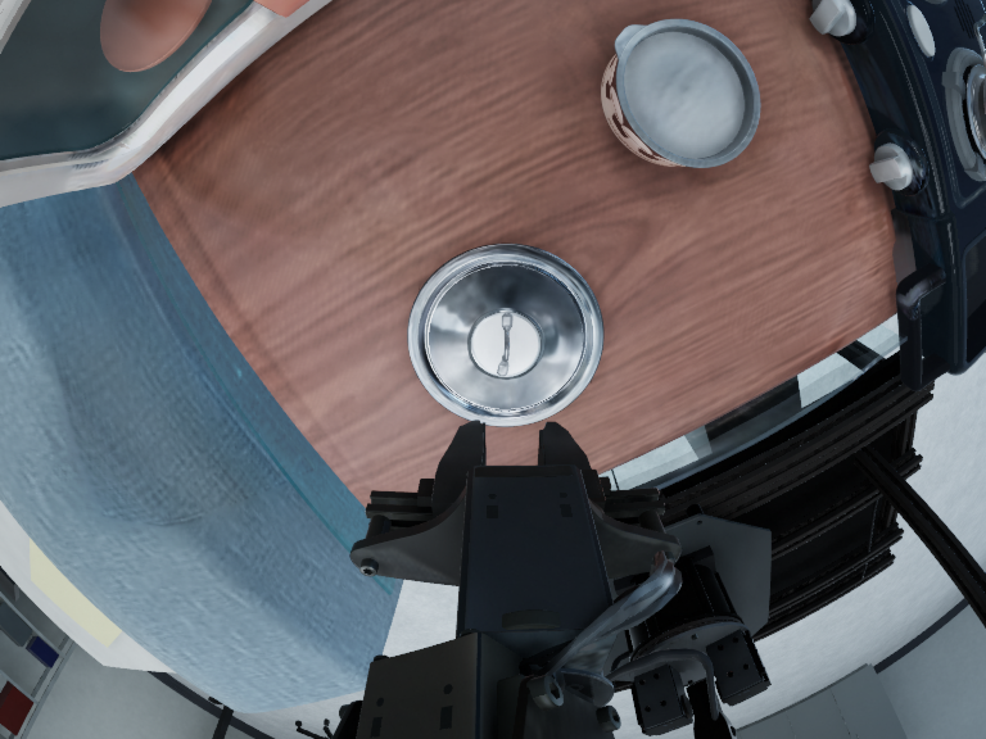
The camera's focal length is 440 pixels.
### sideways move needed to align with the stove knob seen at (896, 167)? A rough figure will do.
Just about 8 inches to the right.

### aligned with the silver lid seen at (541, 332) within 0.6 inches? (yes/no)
No.

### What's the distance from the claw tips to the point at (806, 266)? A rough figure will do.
Estimated at 8 inches.

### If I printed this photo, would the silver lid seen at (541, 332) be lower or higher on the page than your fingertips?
In the photo, the silver lid seen at (541, 332) appears higher than the fingertips.

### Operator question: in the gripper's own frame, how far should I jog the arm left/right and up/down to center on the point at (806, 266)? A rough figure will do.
You'd move 7 inches to the right and 3 inches up.

